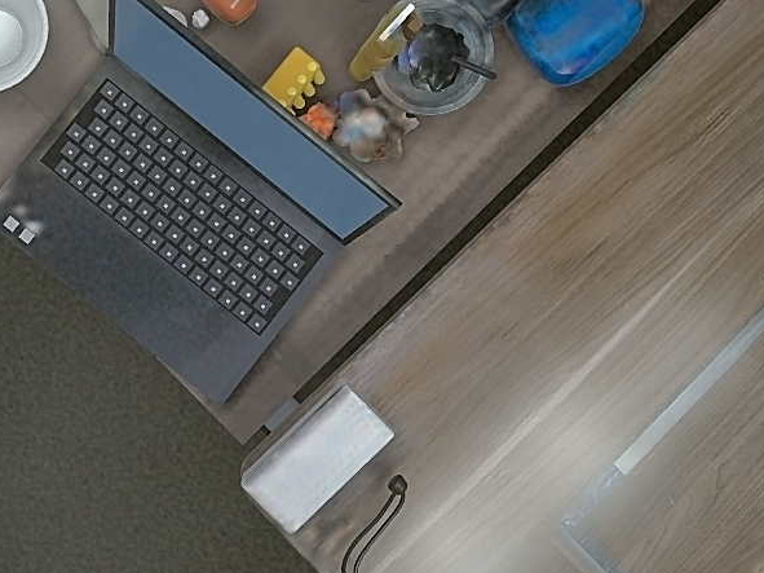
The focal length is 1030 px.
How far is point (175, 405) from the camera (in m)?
1.901
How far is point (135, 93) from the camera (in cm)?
111.0
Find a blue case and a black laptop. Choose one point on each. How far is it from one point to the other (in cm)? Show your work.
Blue case: pixel (551, 18), depth ≈ 111.0 cm
Black laptop: pixel (184, 144), depth ≈ 111.3 cm
Offset in the image plane ≈ 41.7 cm
Depth offset = 111.3 − 111.0 = 0.3 cm
Straight-line distance = √(offset in the image plane² + depth offset²) = √(41.7² + 0.3²) = 41.7 cm
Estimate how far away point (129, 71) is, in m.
1.108
